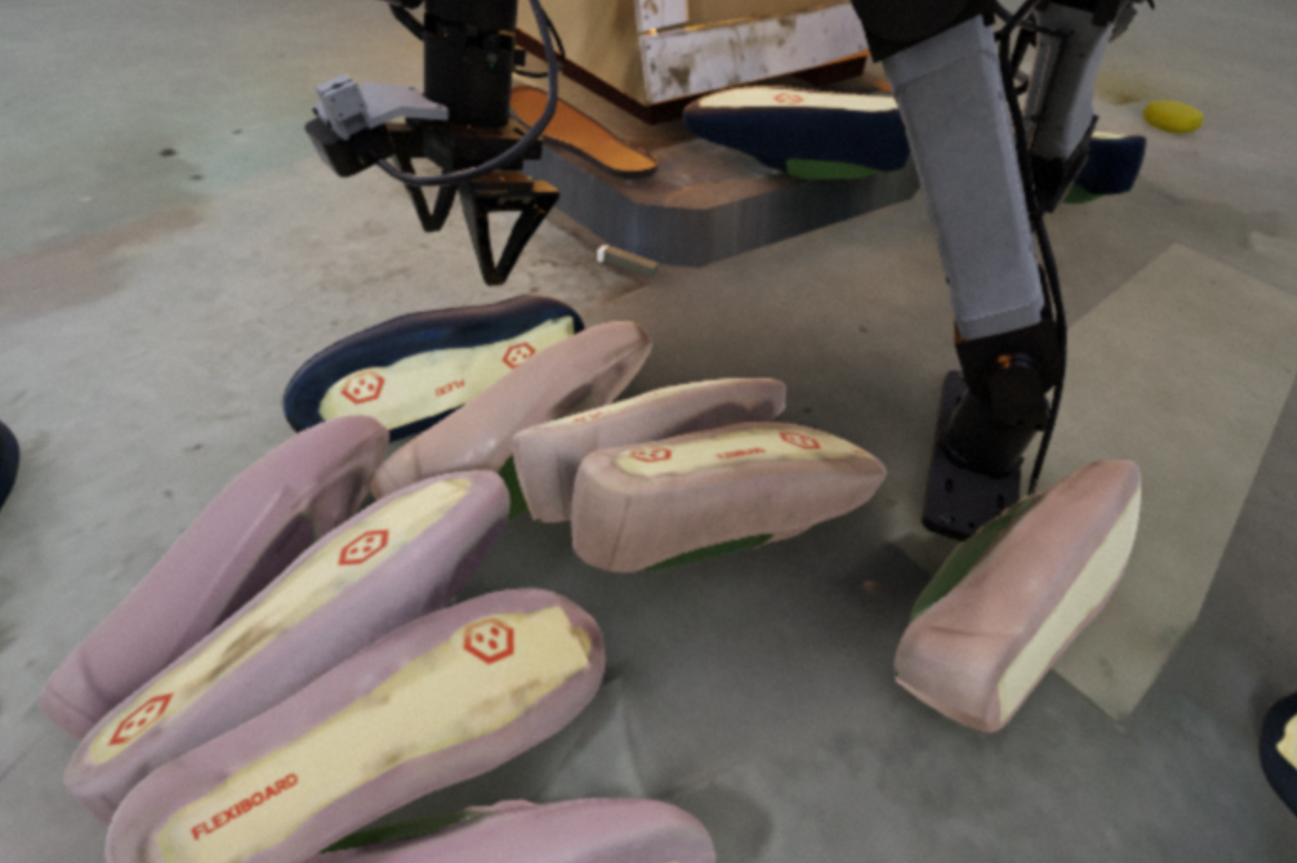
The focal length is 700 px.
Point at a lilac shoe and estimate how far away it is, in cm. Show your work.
Position in the image: (406, 696)
Edge pixels: (315, 680), (385, 815)
Size in pixels = √((385 − 315)² + (815 − 680)²) = 152 px
True size ≈ 7.1 cm
Distance from the camera = focal length × true size / size in pixels = 700 × 7.1 / 152 = 32.7 cm
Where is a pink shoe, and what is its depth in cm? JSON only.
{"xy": [696, 478], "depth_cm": 43.0}
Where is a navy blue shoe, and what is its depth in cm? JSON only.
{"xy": [792, 141], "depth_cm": 73.7}
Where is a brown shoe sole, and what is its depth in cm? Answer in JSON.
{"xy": [571, 137], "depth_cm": 80.2}
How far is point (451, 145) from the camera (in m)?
0.442
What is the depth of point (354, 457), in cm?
46.2
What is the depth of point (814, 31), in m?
0.861
